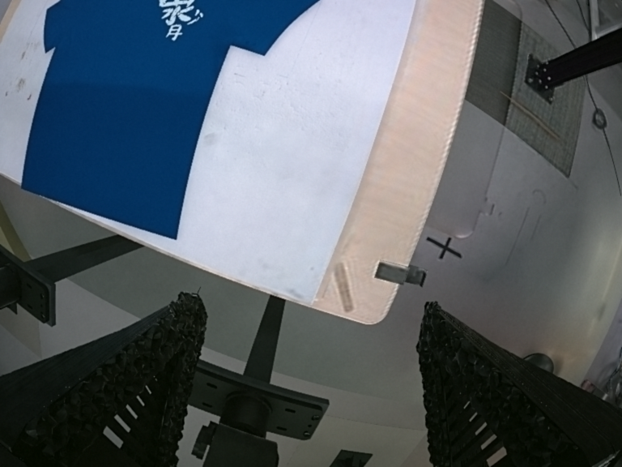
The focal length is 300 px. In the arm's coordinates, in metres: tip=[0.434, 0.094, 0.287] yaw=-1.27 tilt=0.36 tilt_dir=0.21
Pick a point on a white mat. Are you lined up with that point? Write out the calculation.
White mat: at (292, 173)
Where the gripper would land: (309, 226)
Gap right in the picture: about -0.021 m
Gap up in the picture: about 0.061 m
Picture right, in the arm's axes = (cos(yaw), sin(yaw)) = (cos(-1.27), sin(-1.27)) = (0.296, -0.955)
Picture up, in the arm's axes = (-sin(yaw), cos(yaw)) = (0.955, 0.296)
Move = gap right * picture right + gap up * picture up = -0.021 * (0.296, -0.955) + 0.061 * (0.955, 0.296) = (0.052, 0.038) m
New position = tip + move = (0.434, 0.094) + (0.052, 0.038) = (0.486, 0.132) m
Distance to move = sqrt(0.052^2 + 0.038^2) = 0.064 m
Lined up (within 0.02 m)? 0.064 >= 0.02, so no
